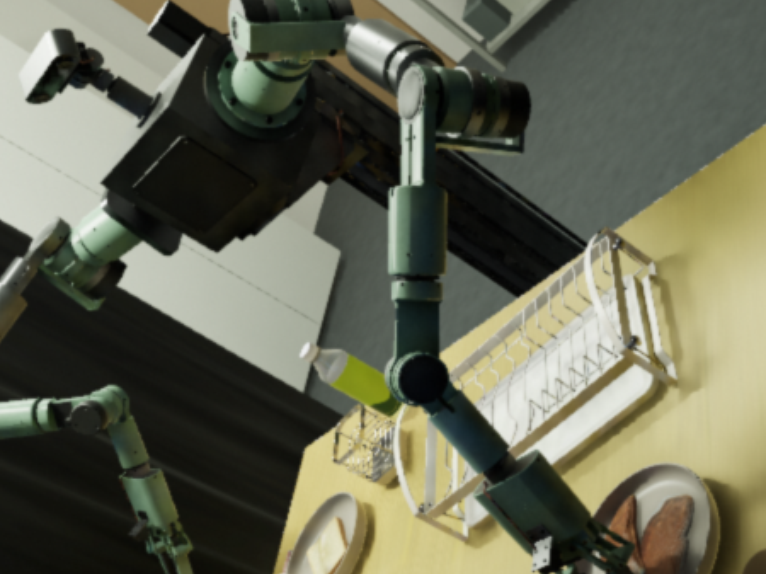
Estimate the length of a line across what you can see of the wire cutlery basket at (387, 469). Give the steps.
Real size ≈ 10.7 cm
Edge pixels: (354, 473), (385, 417)
Size in pixels = sqrt((385 - 354)^2 + (473 - 417)^2) = 64 px
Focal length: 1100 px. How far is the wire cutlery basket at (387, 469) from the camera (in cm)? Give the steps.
Depth = focal length * real size / size in pixels = 1100 * 10.7 / 64 = 183.9 cm
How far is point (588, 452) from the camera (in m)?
1.475
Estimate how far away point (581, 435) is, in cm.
148.2
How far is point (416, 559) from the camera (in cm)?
168.7
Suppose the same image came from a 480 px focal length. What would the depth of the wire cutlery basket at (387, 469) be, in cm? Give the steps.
Depth = focal length * real size / size in pixels = 480 * 10.7 / 64 = 80.2 cm
